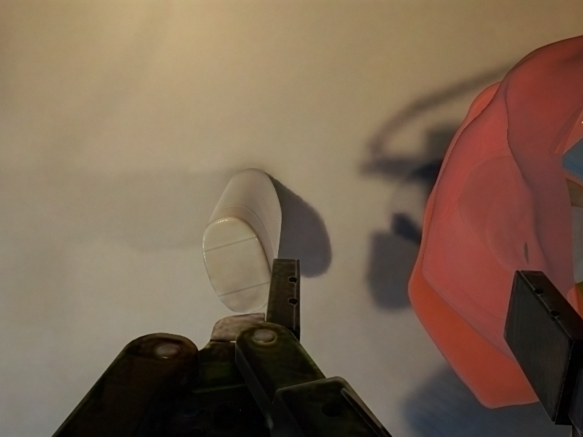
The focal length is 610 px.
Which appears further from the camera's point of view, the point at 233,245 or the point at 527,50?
the point at 527,50

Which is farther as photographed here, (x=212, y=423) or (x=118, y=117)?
(x=118, y=117)

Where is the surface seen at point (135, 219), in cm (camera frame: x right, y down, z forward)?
(-9.8, 0.1, 38.5)

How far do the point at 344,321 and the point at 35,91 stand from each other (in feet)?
0.780

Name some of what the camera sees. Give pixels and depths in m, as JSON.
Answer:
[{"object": "small bottle", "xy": [256, 199], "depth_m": 0.304}]

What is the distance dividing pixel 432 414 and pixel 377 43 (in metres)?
0.248

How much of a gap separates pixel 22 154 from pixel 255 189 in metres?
0.157

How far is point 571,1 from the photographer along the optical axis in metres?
0.347

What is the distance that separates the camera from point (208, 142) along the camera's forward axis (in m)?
0.371

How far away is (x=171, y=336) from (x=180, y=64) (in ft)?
0.884

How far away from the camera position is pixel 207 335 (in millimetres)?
405

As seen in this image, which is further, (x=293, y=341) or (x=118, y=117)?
(x=118, y=117)

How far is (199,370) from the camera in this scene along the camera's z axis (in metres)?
0.118

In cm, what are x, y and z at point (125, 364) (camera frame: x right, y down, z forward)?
(-2.9, 2.6, 10.9)

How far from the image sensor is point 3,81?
14.32 inches

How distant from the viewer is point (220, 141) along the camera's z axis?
371 mm

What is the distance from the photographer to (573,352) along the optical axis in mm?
129

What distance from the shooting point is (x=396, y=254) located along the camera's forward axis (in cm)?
38.8
